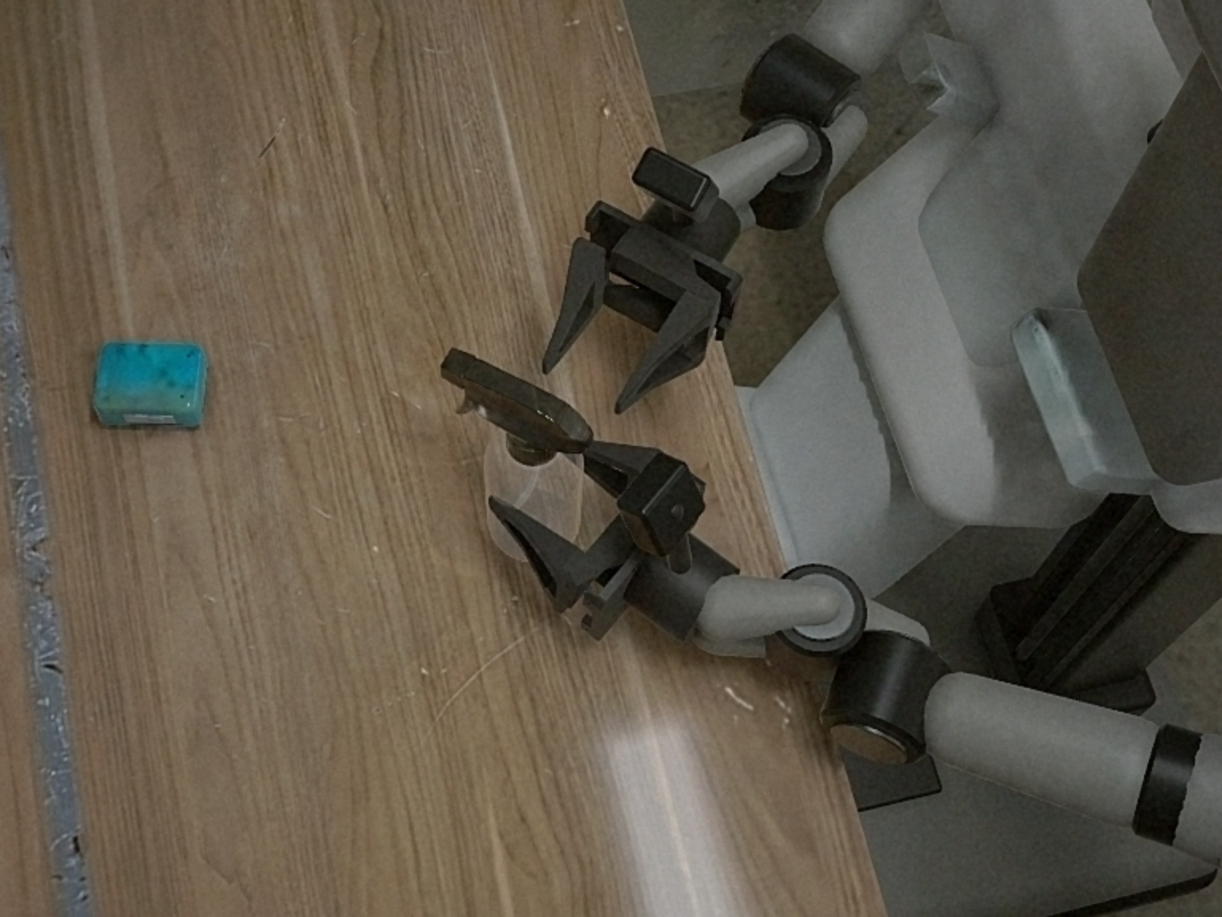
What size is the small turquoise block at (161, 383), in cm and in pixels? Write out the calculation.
Physical size ≈ 7.0 cm
Opposite edges: (95, 382), (206, 385)
Size in the image = sqrt((206 - 95)^2 + (385 - 382)^2) = 111 px
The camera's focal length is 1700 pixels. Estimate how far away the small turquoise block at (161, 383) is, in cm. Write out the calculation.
Depth = focal length * physical size / size in the image = 1700 * 7.0 / 111 = 107.2 cm
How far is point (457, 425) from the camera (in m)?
1.13
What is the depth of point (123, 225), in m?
1.19
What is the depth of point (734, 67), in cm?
229.3
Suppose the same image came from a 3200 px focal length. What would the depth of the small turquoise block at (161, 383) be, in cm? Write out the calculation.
Depth = focal length * physical size / size in the image = 3200 * 7.0 / 111 = 201.8 cm
